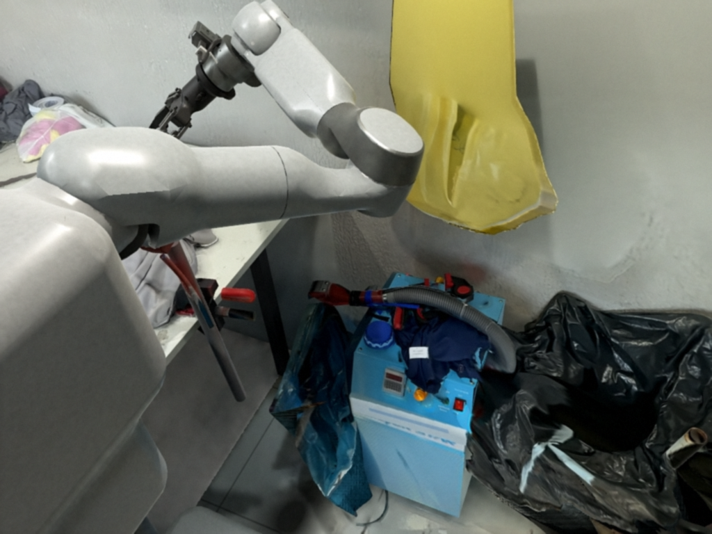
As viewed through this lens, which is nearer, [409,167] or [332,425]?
[409,167]

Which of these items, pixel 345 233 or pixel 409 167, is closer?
pixel 409 167

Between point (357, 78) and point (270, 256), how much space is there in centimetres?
71.4

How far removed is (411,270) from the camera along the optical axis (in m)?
1.529

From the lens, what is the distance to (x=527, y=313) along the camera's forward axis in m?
1.460

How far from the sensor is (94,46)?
146.7 centimetres

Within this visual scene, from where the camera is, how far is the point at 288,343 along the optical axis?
80.57 inches

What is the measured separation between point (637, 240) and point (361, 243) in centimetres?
68.2

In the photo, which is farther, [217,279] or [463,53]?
[217,279]

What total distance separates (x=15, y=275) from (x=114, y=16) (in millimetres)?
1220

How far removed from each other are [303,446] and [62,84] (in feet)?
4.089

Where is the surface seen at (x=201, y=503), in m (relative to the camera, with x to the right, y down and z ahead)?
(-0.462, 0.711, 1.667)

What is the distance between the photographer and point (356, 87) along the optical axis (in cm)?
122.4

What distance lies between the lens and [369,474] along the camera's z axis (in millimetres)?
1587

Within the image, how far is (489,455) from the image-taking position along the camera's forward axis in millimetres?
1269

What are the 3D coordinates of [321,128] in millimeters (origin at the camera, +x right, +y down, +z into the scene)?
(-48, -192, 769)

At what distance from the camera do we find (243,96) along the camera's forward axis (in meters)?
1.369

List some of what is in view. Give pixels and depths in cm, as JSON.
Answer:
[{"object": "navy cloth", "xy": [434, 336], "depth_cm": 122.0}, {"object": "blue plastic bag", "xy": [327, 449], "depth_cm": 150.3}]
